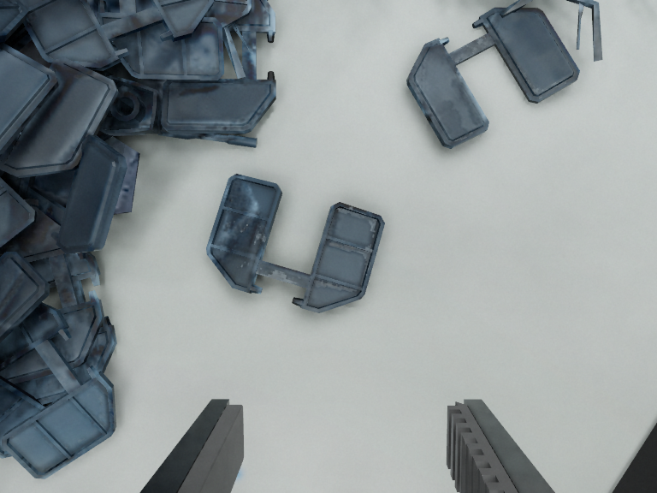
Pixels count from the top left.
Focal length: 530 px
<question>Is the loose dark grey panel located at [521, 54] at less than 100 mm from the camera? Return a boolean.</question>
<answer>False</answer>
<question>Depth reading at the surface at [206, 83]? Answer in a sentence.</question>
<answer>The distance between the lens and the surface at [206, 83] is 208 mm.</answer>
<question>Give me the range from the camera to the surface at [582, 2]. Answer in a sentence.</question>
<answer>By my estimate, the surface at [582, 2] is 205 mm from the camera.</answer>
